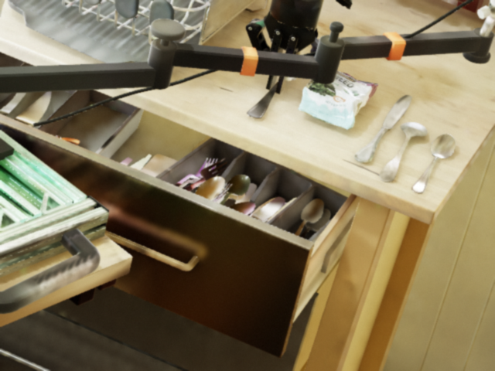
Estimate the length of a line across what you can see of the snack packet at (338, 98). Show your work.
Actual size ~ 9.5 cm
Opposite edges: (304, 87), (361, 106)
Size in the image = sqrt((361 - 304)**2 + (106 - 87)**2) = 60 px
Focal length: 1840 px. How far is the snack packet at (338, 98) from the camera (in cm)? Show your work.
Distance = focal length * actual size / size in the image = 1840 * 9.5 / 60 = 291.3 cm
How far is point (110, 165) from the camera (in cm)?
261.0
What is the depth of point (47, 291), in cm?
224.8
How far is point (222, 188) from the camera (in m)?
2.850
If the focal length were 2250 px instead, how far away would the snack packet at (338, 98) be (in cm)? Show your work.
Distance = focal length * actual size / size in the image = 2250 * 9.5 / 60 = 356.2 cm
